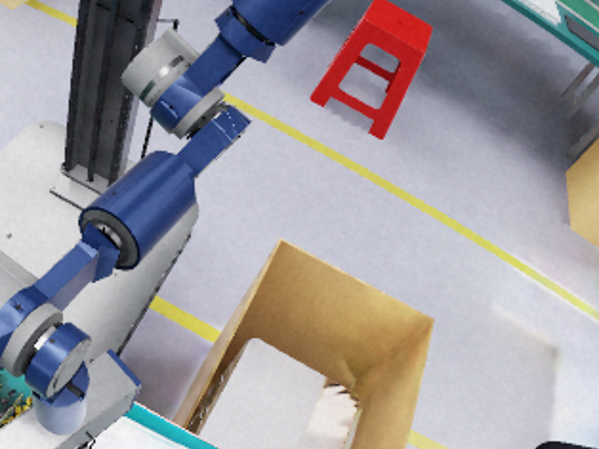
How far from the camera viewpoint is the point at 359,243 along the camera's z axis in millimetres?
2019

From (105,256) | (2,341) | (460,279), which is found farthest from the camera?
(460,279)

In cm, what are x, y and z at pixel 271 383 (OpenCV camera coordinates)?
(-5.6, 33.9, 117.4)

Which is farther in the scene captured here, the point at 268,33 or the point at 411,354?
the point at 411,354

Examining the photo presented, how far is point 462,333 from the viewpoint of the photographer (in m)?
1.960

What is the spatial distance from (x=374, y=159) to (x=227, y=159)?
2.130 ft

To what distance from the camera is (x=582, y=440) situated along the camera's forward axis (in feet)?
6.190

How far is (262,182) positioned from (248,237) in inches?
10.11

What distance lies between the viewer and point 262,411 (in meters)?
1.128

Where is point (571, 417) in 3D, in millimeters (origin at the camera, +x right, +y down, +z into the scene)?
(1066, 732, 1929)

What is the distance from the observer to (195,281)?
66.15 inches

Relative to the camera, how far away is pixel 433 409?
68.12 inches

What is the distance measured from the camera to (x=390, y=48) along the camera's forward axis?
2.142 m

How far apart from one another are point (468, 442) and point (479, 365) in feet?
0.985

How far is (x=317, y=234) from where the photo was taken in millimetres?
1971

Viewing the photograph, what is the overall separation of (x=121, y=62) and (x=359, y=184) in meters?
1.337

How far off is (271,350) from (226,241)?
0.653 meters

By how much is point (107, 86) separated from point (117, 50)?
0.098m

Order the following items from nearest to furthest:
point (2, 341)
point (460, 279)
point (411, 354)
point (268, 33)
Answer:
point (2, 341), point (268, 33), point (411, 354), point (460, 279)

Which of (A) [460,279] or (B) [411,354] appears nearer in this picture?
(B) [411,354]

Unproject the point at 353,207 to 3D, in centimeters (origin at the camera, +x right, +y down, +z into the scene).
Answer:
(20.5, -6.4, 211.4)

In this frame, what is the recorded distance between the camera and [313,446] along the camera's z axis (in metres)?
1.124
